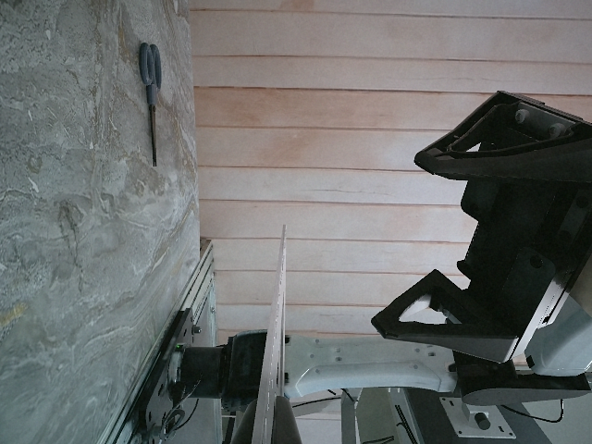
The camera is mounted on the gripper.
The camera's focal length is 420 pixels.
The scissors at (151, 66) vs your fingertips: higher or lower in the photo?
Higher.
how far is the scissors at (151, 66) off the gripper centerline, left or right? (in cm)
14.4 cm left.
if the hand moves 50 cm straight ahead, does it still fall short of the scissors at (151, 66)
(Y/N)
N.
